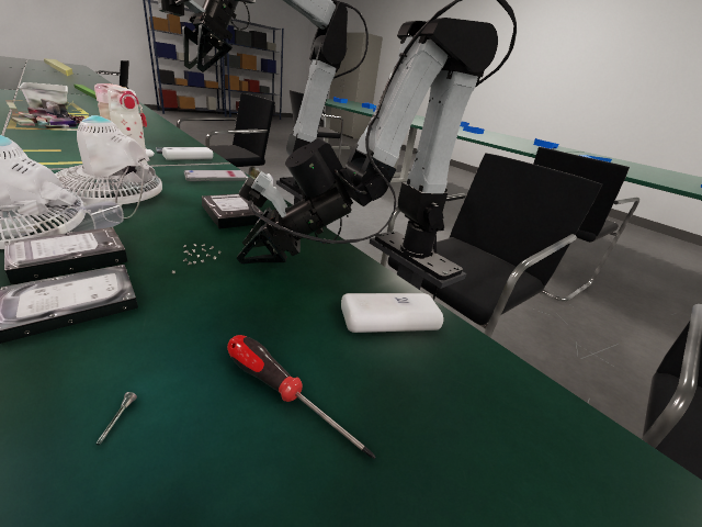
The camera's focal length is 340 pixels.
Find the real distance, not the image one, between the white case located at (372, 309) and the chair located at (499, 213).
117.3 cm
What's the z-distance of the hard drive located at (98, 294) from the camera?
45.0 cm
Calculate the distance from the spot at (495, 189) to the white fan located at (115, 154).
135.1 cm
